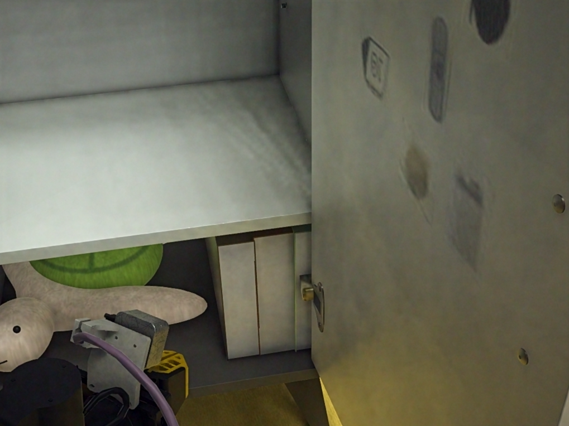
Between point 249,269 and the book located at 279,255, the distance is 1.3in.
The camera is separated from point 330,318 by 29.2in.
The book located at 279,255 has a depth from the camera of 30.8in.
